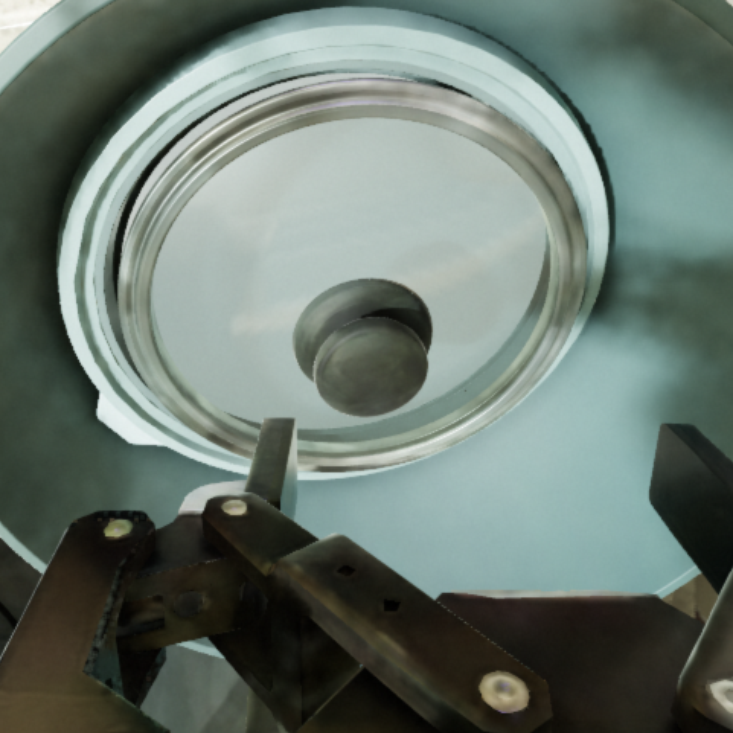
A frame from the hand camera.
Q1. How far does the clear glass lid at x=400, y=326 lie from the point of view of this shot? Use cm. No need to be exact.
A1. 24 cm

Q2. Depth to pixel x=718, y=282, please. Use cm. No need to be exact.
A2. 25 cm

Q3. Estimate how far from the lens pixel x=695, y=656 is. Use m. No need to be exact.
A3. 0.08 m

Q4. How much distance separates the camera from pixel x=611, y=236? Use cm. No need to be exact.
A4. 28 cm

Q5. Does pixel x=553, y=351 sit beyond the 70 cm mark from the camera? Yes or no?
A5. no

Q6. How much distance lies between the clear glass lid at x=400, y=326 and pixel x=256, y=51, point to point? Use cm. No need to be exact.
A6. 10 cm

